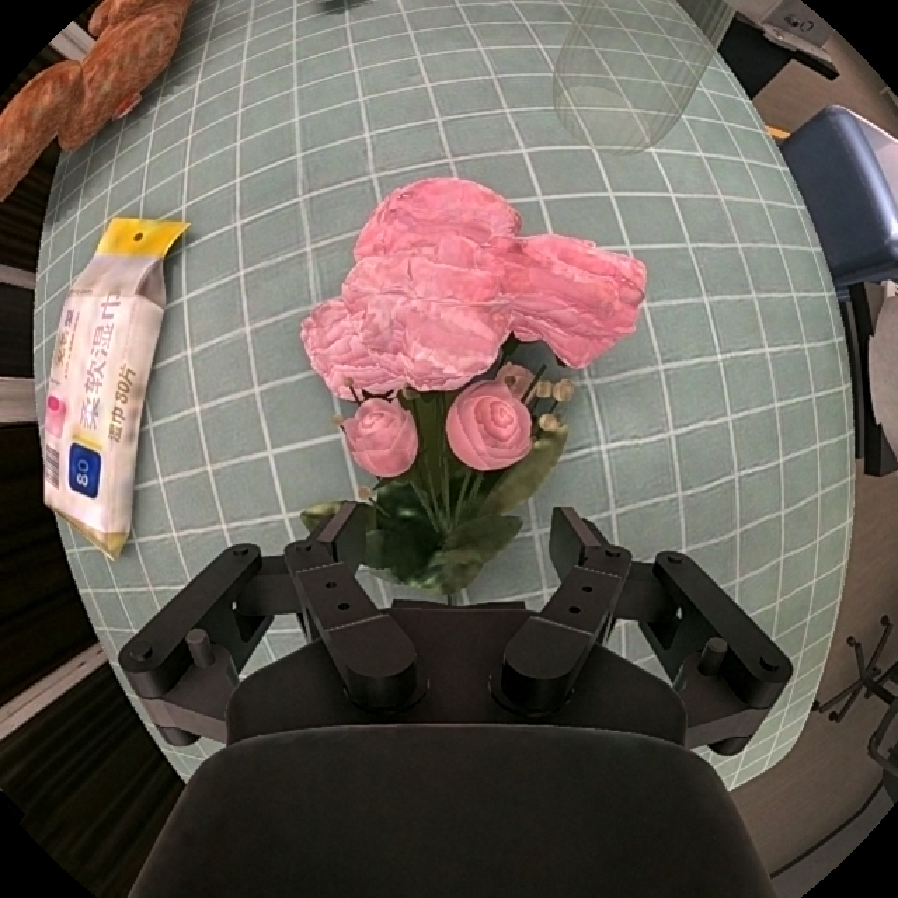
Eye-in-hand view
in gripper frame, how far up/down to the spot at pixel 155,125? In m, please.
Up: 0.308 m
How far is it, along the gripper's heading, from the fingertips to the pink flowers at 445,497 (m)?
0.026 m
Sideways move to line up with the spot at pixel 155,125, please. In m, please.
Left: 0.275 m
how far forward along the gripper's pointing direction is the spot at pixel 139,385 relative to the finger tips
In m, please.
0.065 m
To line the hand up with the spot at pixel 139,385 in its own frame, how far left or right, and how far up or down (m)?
Left: 0.216 m / up: 0.060 m
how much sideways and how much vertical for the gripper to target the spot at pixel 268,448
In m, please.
Left: 0.114 m / up: 0.015 m
